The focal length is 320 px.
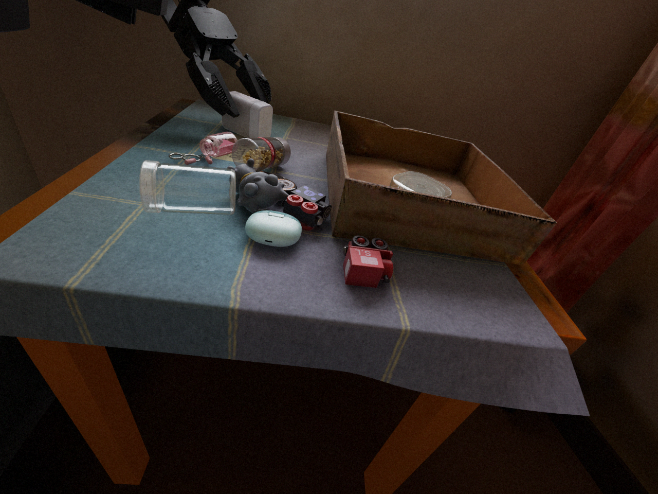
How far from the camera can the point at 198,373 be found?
779 mm

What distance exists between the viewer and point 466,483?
2.292 ft

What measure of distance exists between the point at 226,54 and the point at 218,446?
763 millimetres

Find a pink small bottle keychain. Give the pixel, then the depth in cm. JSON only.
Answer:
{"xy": [224, 140], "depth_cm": 46.4}

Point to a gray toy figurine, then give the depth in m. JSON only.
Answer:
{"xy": [253, 196], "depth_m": 0.354}

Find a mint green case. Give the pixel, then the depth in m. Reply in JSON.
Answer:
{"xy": [257, 226], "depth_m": 0.321}

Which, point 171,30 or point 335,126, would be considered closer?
point 335,126

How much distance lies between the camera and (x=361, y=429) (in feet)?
2.45

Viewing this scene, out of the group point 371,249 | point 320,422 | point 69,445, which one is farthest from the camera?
point 320,422

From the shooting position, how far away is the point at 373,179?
0.49 m

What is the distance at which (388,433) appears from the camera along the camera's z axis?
2.467 ft

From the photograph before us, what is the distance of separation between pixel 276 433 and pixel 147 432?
26.7 centimetres

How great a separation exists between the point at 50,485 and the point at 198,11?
0.74m

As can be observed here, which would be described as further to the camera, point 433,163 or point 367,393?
point 367,393

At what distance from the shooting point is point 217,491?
607 mm

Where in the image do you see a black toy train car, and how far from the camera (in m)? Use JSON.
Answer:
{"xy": [309, 216], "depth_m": 0.361}

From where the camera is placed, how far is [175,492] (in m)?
0.59

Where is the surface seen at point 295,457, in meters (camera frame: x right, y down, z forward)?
(-0.071, 0.452, 0.676)

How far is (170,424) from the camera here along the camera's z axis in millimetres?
680

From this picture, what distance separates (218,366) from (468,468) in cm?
63.9

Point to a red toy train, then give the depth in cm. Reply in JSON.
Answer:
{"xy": [356, 267], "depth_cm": 29.4}

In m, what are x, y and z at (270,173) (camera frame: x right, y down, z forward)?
(-0.080, -0.100, 0.432)

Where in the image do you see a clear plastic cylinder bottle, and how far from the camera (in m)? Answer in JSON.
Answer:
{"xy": [205, 183], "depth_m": 0.325}
